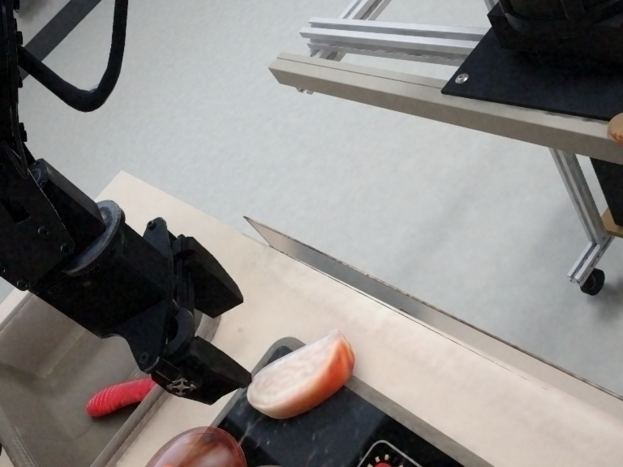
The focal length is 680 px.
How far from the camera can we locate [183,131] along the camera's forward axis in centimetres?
208.7

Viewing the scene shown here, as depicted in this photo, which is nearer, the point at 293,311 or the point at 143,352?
the point at 143,352

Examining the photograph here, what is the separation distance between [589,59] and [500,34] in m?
0.060

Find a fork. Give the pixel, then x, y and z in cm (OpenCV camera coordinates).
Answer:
[124,394], at (-15.0, 12.9, 54.6)

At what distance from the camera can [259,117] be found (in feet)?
6.231

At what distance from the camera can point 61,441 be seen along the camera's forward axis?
0.543 m

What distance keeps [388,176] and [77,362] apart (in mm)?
948

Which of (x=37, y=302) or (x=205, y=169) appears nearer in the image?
(x=37, y=302)

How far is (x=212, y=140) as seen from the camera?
1961mm

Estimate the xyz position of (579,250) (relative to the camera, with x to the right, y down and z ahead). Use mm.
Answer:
(436, 27, 1109)

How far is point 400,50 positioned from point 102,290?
313 millimetres

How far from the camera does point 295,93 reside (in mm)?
1875

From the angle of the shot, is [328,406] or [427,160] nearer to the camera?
[328,406]

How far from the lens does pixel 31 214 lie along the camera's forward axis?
0.278 metres

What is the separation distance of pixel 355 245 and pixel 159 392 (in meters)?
0.965

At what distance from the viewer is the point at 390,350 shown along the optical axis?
377 millimetres

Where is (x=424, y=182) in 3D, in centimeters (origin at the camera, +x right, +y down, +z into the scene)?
(23.1, -10.4, 139.4)

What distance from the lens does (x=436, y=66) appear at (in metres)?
1.610
